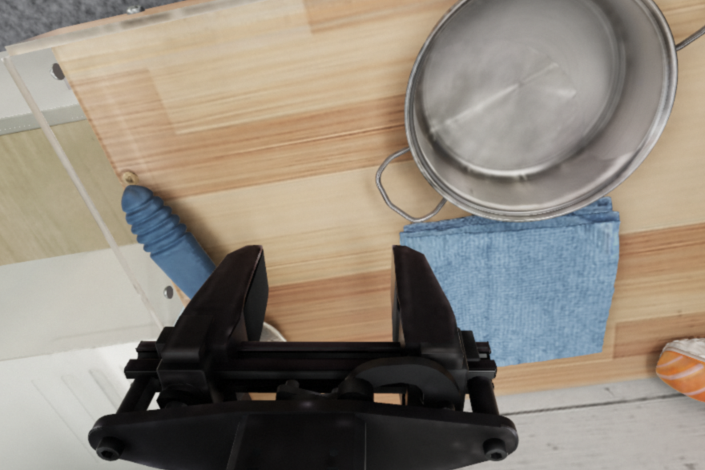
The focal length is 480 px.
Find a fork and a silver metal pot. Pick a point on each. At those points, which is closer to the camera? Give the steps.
Fork: pixel (181, 255), depth ≈ 22.7 cm
Silver metal pot: pixel (513, 114), depth ≈ 20.6 cm
Comparison: 20.6 < 22.7
Closer to the camera: silver metal pot
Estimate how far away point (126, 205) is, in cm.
21.8
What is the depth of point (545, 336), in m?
0.27
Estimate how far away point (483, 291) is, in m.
0.25
